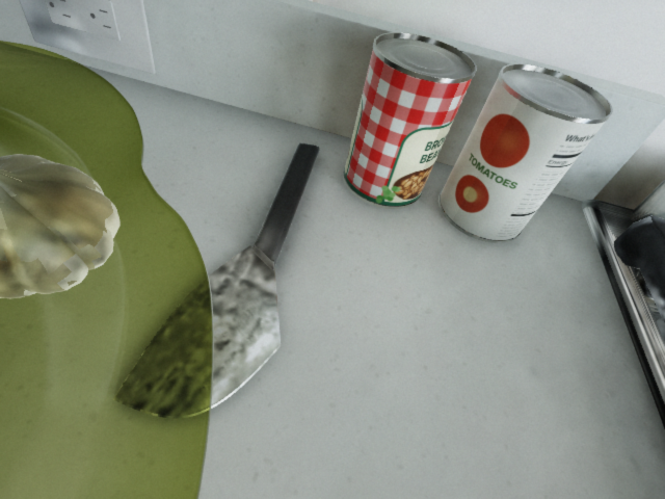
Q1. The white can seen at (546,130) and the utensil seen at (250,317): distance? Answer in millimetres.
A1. 214 mm

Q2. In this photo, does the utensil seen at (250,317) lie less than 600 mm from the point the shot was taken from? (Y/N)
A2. Y

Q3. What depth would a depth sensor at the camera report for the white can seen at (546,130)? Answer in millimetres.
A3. 237 mm

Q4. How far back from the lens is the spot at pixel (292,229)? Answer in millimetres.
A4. 282 mm

